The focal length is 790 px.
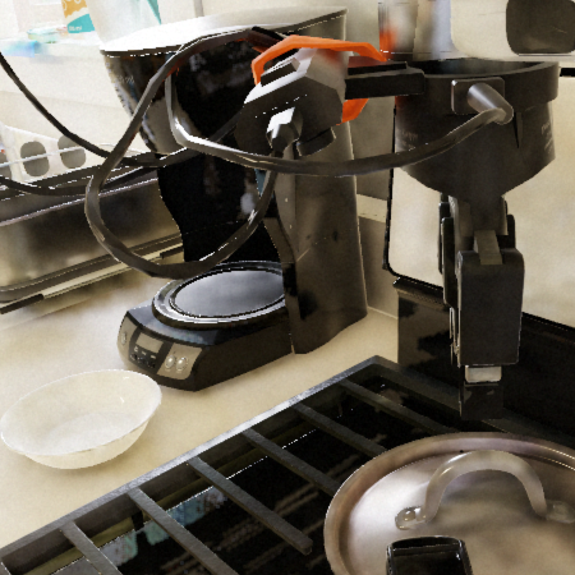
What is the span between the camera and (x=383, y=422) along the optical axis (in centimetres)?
67.2

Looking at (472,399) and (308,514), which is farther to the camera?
(308,514)

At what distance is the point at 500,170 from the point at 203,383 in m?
0.455

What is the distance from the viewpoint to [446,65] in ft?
1.134

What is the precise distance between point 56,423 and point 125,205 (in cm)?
33.1

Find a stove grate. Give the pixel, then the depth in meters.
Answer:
[421, 386], 0.650 meters

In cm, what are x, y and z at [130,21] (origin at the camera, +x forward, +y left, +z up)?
(122.8, 23.6, 40.1)

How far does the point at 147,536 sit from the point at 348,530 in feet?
0.539

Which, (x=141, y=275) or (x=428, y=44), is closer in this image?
(x=428, y=44)

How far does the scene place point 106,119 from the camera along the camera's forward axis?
140.5 centimetres

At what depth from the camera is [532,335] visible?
23.50 inches

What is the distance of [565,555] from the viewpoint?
43.3cm

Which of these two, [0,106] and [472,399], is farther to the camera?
[0,106]

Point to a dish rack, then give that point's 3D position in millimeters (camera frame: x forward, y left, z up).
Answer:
[41,238], at (911, 278, 55)

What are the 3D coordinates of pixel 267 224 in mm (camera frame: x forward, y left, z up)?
(741, 18, 58)

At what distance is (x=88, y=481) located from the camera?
0.638m

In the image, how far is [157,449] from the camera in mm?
670

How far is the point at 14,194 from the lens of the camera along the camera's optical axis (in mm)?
937

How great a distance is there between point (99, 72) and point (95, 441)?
835 mm

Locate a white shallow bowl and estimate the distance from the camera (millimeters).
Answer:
(106, 401), 733 millimeters
